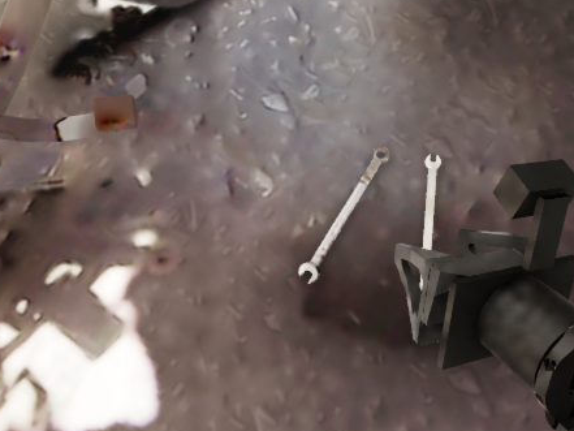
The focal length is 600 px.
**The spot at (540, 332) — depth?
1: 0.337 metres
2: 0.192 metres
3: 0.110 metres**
1: 0.337 metres

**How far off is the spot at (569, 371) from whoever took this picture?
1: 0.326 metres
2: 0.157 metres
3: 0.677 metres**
1: 0.326 metres

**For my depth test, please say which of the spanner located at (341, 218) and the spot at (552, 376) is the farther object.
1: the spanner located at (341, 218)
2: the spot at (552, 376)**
1: the spanner located at (341, 218)

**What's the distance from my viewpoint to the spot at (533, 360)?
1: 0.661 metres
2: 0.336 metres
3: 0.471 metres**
2: 0.336 metres

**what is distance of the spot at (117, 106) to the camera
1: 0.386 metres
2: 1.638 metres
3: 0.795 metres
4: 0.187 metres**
1: 0.386 metres

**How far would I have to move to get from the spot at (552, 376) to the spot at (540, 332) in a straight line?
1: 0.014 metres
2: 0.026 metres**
2: 0.026 metres

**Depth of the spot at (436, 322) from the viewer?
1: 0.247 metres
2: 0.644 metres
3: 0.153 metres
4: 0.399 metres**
4: 0.399 metres

